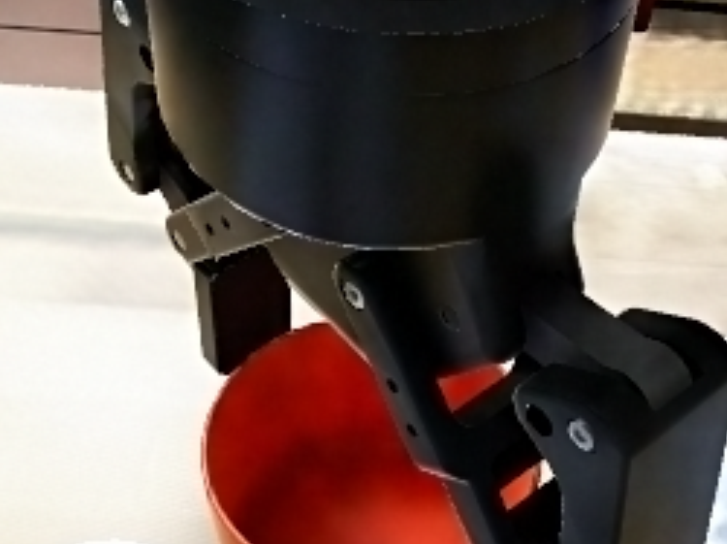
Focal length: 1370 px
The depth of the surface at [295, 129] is 0.186 m.
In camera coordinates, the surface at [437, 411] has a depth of 0.234 m.
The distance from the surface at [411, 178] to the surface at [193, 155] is 0.036 m.
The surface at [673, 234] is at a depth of 0.412 m.
